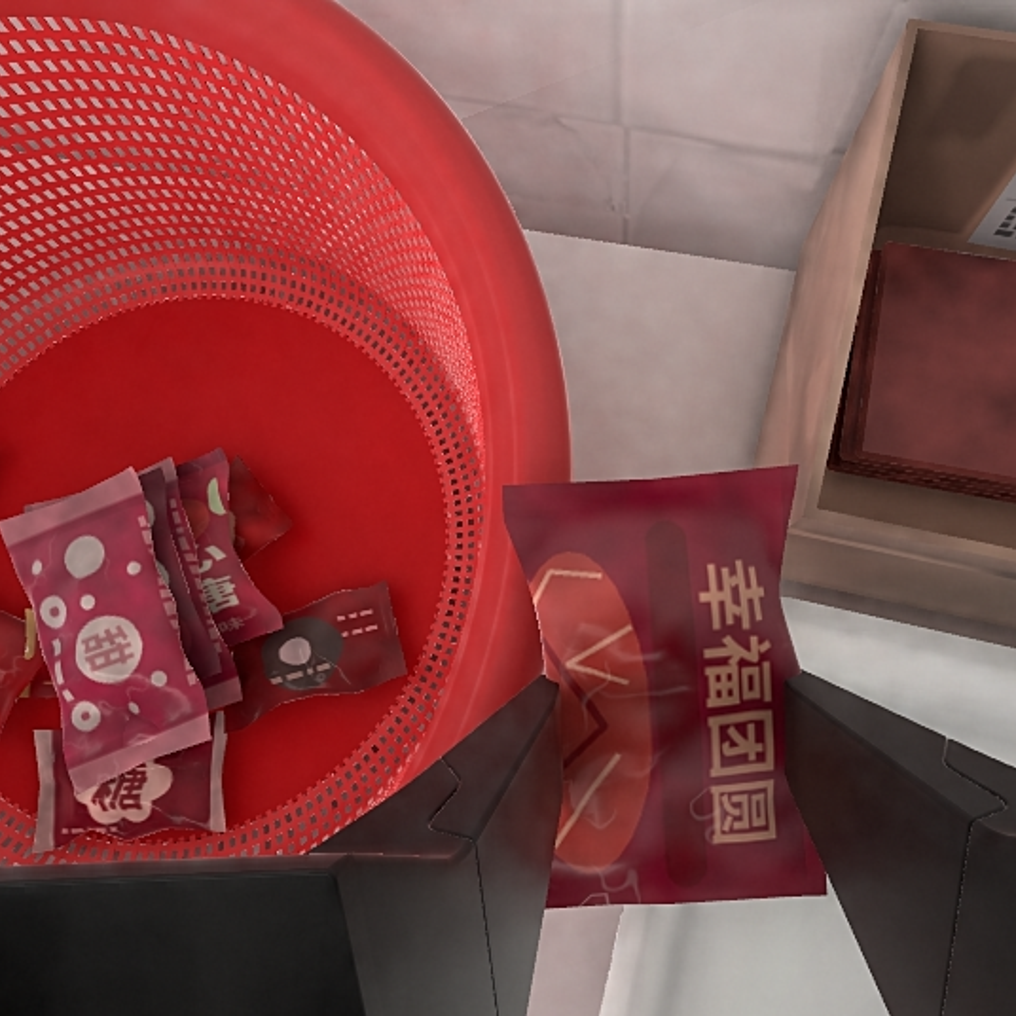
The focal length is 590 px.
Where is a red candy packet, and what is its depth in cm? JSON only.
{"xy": [347, 626], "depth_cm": 23.2}
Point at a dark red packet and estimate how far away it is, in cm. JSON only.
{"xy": [673, 664], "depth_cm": 9.6}
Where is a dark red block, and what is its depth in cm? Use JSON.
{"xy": [971, 336], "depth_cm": 23.0}
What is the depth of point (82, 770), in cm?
19.2
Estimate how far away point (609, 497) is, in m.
0.102
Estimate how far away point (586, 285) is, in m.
0.270
